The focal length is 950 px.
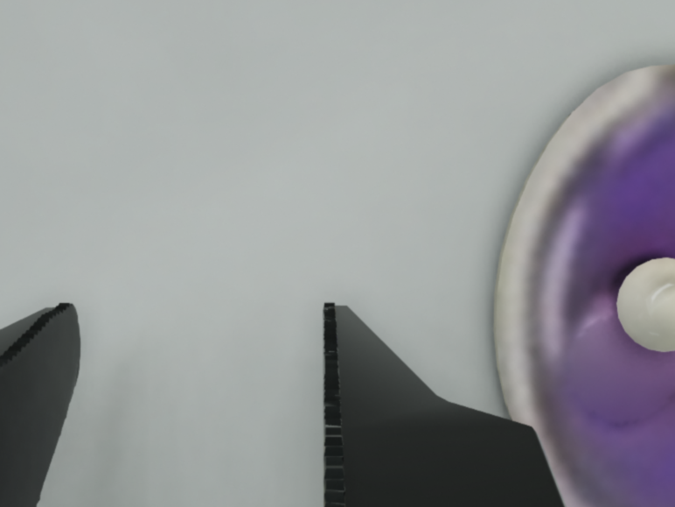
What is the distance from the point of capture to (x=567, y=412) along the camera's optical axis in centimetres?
12.6

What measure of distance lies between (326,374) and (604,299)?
6.8 centimetres

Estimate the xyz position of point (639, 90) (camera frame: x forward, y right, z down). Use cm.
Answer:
(12.5, 4.0, -2.1)

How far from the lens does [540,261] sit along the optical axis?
126 mm

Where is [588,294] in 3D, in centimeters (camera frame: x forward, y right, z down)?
(12.6, 3.3, 0.5)

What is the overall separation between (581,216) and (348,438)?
0.253 ft

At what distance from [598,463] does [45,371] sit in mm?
77

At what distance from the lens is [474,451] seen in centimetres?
5.6

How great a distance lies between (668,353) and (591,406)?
0.012 meters

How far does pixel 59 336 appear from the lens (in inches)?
3.36

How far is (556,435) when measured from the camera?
0.126 metres

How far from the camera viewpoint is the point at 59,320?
0.281ft

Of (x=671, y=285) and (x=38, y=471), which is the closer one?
(x=38, y=471)

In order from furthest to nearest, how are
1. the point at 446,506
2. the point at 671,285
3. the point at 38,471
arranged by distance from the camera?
the point at 671,285 → the point at 38,471 → the point at 446,506

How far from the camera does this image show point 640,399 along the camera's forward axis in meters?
0.126

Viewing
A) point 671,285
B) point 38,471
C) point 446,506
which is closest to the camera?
point 446,506

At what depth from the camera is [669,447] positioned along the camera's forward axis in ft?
0.414

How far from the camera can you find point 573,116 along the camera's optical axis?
0.125 metres

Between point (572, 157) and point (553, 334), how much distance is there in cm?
2.4

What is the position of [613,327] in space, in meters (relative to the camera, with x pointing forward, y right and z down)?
(0.126, 0.037, 0.010)

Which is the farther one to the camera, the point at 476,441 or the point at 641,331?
the point at 641,331

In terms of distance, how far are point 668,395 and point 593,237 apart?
0.076 ft

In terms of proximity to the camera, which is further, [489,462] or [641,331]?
[641,331]
